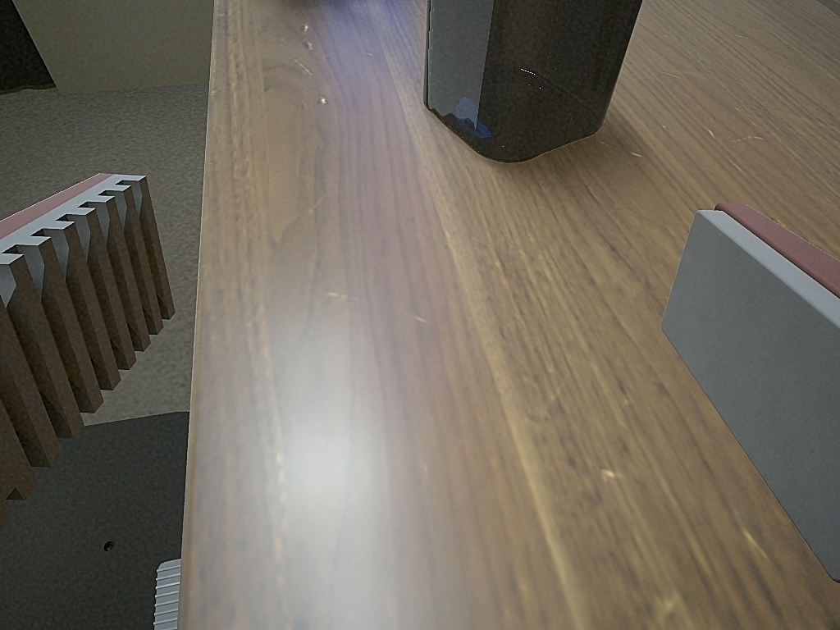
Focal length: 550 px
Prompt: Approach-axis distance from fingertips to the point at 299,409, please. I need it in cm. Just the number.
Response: 7.9

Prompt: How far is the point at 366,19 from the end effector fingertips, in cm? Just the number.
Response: 37.2

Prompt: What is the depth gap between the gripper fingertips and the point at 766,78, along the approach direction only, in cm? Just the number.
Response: 31.5

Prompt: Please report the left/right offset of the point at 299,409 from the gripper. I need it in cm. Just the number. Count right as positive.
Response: -4.4

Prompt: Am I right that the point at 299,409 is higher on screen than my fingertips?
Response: no

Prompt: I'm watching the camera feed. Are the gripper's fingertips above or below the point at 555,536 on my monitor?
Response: above

